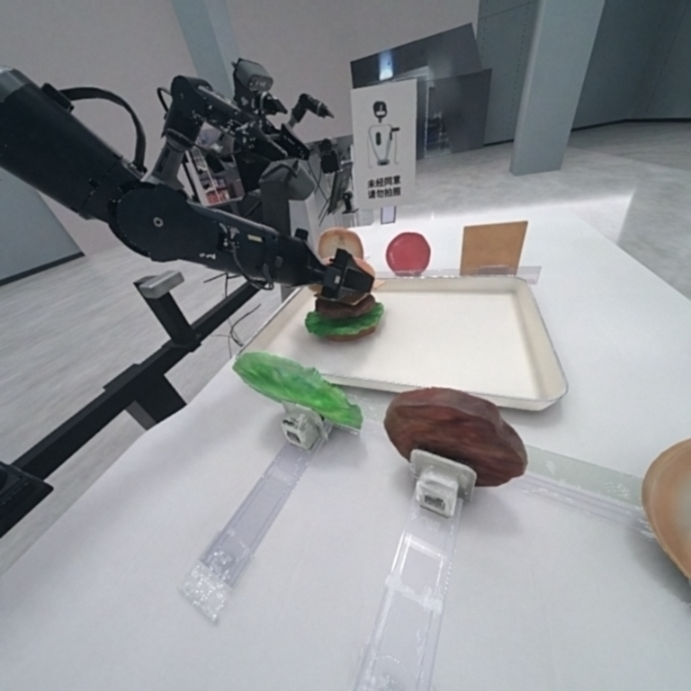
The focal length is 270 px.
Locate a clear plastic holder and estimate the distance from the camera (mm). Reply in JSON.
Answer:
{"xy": [402, 648], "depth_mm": 144}

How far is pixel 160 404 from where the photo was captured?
47.4 centimetres

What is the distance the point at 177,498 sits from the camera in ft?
0.781

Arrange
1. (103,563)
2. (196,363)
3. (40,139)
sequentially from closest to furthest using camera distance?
(40,139), (103,563), (196,363)

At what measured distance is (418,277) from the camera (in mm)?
450

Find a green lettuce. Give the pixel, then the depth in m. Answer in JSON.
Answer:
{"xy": [310, 389], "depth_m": 0.210}

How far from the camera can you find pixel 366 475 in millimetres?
226

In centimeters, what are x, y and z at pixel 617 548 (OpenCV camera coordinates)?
(16.7, 12.5, 16.4)

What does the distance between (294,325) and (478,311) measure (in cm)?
28.0

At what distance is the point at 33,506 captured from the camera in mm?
262

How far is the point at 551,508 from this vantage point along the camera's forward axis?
18.6cm

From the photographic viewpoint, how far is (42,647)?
172mm

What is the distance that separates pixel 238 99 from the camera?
0.471m

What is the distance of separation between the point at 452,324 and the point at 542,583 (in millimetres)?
273

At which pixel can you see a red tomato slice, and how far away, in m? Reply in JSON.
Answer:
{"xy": [411, 245], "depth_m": 0.461}

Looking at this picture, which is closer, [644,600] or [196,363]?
[644,600]

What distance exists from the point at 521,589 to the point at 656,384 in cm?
23.3

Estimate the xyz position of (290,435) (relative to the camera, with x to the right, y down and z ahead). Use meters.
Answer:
(-0.049, 0.080, 0.239)

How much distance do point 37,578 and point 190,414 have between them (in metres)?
0.158

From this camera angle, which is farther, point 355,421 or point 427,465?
point 355,421
